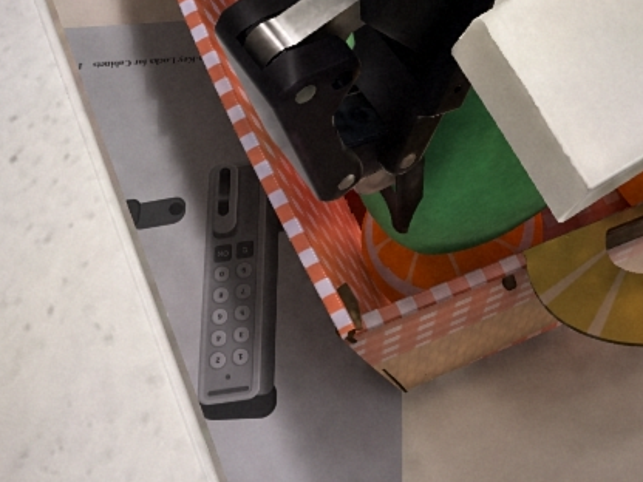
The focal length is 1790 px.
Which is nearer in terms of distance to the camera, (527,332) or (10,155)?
(10,155)

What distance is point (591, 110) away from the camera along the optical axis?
294mm

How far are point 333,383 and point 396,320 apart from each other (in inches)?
4.19

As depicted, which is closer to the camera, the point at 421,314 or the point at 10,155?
the point at 10,155

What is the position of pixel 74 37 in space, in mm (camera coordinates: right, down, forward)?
(-91, -75, 665)

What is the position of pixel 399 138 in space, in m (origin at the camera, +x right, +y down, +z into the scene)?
(0.019, -0.025, 0.437)

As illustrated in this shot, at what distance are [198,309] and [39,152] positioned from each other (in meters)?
0.16

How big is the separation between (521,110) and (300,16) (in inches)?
4.25

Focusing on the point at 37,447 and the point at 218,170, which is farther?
the point at 218,170

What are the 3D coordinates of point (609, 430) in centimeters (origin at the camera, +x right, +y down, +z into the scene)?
(9.1, 6.0, 56.7)

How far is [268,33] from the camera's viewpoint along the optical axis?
395 mm

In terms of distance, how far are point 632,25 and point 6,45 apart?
21.9 cm

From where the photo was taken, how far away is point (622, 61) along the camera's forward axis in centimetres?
29.7

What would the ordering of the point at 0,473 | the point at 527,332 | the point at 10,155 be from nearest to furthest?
the point at 0,473 → the point at 10,155 → the point at 527,332

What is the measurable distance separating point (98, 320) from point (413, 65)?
0.318ft

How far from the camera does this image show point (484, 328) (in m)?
0.54

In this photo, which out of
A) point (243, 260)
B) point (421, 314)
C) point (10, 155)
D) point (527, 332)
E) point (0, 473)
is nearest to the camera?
point (0, 473)

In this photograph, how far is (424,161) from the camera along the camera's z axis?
0.46 meters

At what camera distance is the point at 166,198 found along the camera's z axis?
628 millimetres

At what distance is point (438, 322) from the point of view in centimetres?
50.7

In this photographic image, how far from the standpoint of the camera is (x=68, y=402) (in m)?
0.42

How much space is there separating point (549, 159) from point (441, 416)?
287 millimetres

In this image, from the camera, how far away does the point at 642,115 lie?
0.971 feet
